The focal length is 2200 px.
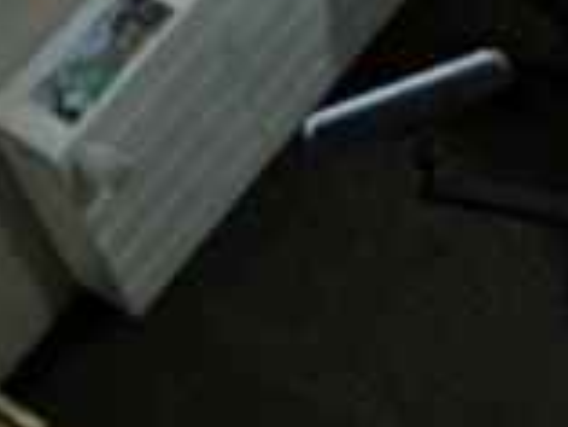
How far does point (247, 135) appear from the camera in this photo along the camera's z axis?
10.134 feet

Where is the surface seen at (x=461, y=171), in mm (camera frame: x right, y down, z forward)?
(267, -62, 3307)

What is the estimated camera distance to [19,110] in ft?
9.054

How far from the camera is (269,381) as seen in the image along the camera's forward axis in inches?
125.60

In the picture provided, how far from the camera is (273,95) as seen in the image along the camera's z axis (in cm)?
309.1

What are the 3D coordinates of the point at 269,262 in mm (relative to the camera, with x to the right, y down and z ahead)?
(-21, 72, 3284)

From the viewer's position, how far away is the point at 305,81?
3157 mm

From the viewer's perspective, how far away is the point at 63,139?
2.727 metres

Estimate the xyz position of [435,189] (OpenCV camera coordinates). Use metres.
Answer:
(0.127, -0.019, 1.837)

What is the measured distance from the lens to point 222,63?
9.612 ft

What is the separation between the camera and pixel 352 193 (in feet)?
10.887

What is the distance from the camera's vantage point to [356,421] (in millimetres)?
3138
